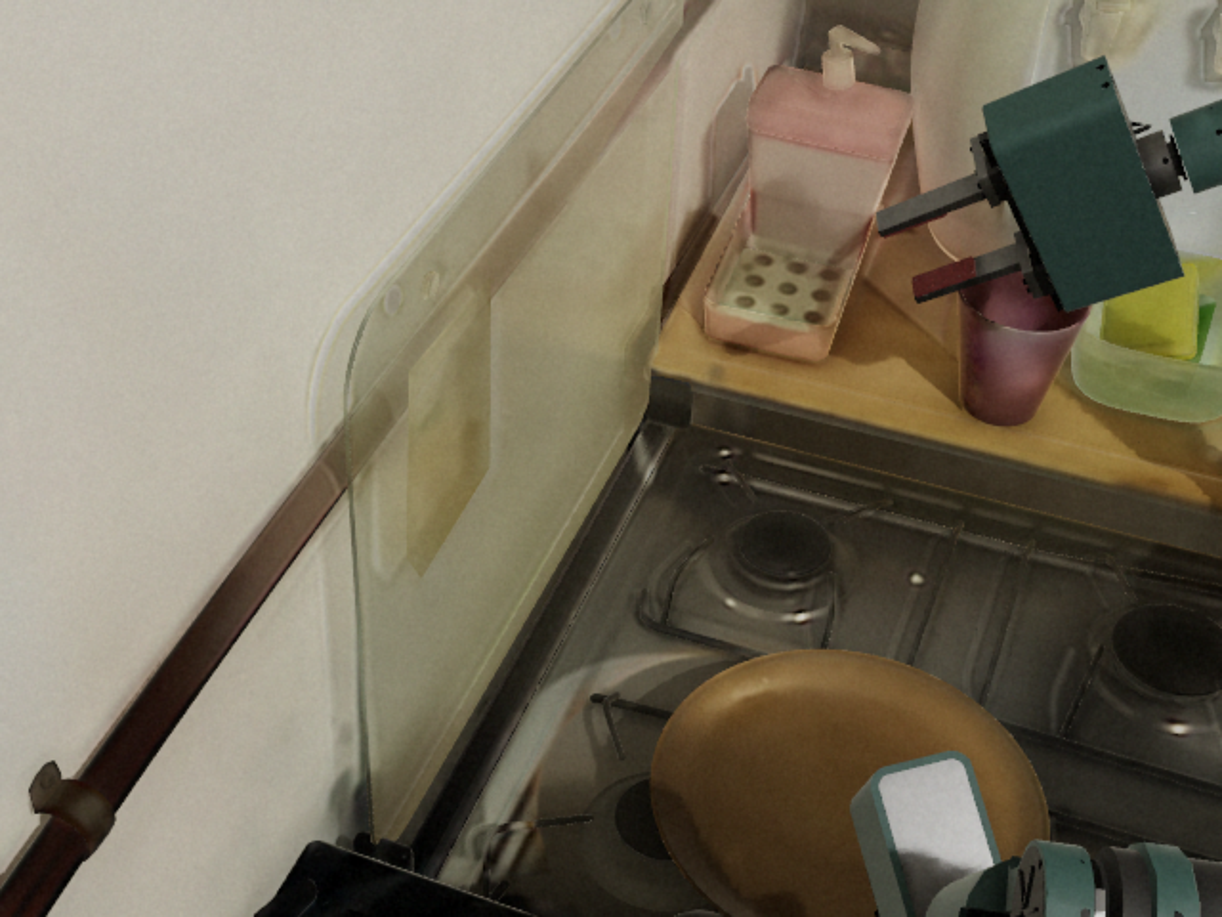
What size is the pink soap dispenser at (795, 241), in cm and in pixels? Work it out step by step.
Physical size ~ 16.8 cm
Endpoints: (767, 351), (821, 145)
Apparent size = sqrt((821 - 767)**2 + (351 - 145)**2) = 213 px
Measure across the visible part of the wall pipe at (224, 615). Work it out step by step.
Physical size ~ 2.1 cm
Endpoints: (206, 603), (244, 630)
Apparent size = sqrt((244 - 206)**2 + (630 - 603)**2) = 47 px
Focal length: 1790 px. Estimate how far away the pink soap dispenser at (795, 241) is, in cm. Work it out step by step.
Distance = focal length * physical size / apparent size = 1790 * 16.8 / 213 = 141.2 cm
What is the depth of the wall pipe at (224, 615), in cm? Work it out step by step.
Distance = focal length * physical size / apparent size = 1790 * 2.1 / 47 = 80.0 cm
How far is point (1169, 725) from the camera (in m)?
1.203
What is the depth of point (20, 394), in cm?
61.7
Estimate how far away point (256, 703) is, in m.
0.887
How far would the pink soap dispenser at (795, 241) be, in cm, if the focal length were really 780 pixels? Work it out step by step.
Distance = focal length * physical size / apparent size = 780 * 16.8 / 213 = 61.5 cm
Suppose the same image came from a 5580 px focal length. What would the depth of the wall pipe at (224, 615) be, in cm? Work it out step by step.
Distance = focal length * physical size / apparent size = 5580 * 2.1 / 47 = 249.3 cm
